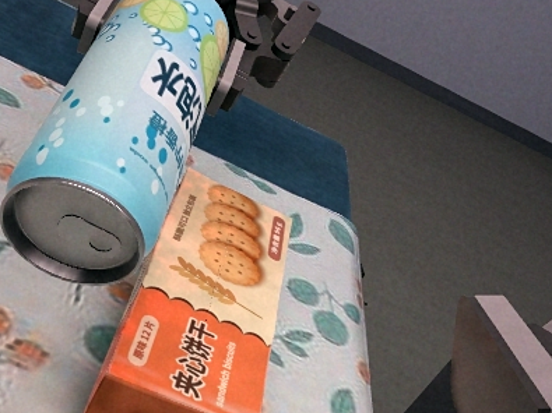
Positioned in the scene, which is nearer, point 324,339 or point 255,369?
point 255,369

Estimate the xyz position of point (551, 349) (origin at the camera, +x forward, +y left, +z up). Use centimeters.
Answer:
(11.6, -4.3, -2.3)

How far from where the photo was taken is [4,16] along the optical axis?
2.340ft

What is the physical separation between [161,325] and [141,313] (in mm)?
13

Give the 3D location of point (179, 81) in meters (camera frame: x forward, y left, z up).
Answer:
(0.285, 0.038, 0.049)

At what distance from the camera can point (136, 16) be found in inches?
11.90

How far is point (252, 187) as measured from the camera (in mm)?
672

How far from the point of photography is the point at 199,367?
0.386 metres

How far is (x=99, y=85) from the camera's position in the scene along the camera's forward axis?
26.5 centimetres

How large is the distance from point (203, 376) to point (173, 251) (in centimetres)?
9.9

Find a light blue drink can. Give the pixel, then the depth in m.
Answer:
(71,194), 0.239 m

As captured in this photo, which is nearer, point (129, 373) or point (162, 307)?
point (129, 373)

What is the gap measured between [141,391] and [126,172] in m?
0.155

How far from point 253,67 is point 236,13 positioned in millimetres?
28

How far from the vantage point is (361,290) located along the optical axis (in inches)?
24.60

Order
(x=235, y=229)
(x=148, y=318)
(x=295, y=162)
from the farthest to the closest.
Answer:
1. (x=295, y=162)
2. (x=235, y=229)
3. (x=148, y=318)

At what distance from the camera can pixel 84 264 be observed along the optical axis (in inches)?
10.37

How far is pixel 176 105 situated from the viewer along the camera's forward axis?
0.911 feet
